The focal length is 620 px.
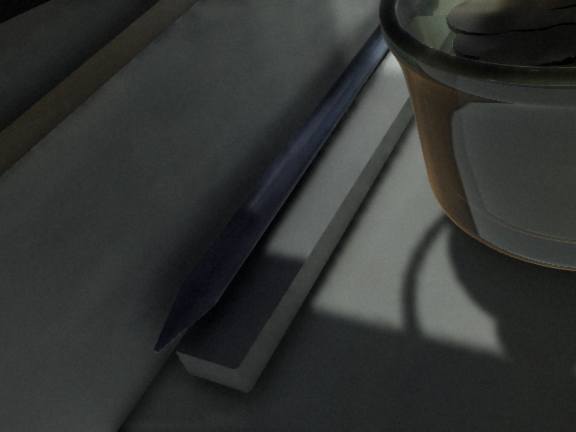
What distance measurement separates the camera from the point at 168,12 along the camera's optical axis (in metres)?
0.134

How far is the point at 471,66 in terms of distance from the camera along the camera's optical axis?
10.1 cm

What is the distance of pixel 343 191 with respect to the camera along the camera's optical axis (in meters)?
0.155

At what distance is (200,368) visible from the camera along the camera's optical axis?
128 millimetres

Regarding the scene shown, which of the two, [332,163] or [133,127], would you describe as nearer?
[133,127]

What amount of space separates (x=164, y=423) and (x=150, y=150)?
5.6 centimetres

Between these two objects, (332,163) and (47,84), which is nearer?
(47,84)

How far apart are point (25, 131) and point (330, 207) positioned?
73 mm

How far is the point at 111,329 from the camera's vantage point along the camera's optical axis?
0.124 m

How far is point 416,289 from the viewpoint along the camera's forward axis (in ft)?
0.450

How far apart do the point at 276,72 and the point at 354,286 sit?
6.1cm

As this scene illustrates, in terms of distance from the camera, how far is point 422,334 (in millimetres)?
128

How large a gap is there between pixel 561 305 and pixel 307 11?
10.2cm

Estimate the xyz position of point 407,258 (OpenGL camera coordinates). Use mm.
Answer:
(27, -10, -145)

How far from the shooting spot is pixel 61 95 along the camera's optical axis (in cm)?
11.6

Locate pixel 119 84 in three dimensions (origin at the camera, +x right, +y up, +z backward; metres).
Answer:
(-0.032, 0.025, -0.118)
